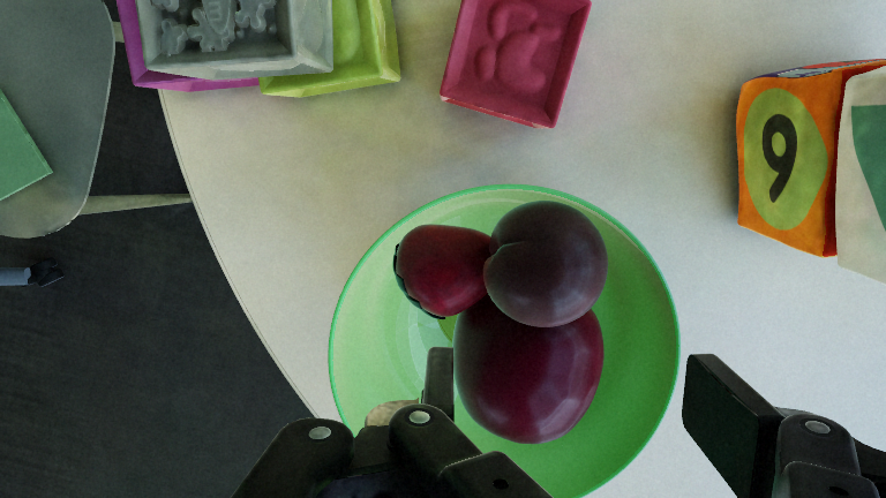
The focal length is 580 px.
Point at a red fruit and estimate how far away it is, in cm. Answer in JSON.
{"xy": [447, 254], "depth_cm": 26.1}
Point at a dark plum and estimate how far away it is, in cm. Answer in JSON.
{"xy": [542, 243], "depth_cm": 22.6}
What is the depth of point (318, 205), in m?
0.324
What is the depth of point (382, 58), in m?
0.291
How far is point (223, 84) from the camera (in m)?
0.307
